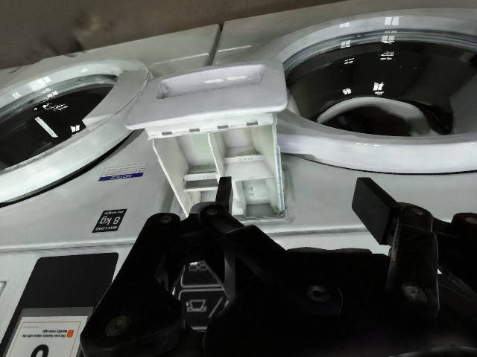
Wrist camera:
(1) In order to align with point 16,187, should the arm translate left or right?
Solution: left
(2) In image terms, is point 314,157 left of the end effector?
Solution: no
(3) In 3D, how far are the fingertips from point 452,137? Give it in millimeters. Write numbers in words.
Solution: two hundred forty-nine millimetres
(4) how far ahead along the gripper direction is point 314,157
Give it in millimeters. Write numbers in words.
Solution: one hundred eighty-five millimetres
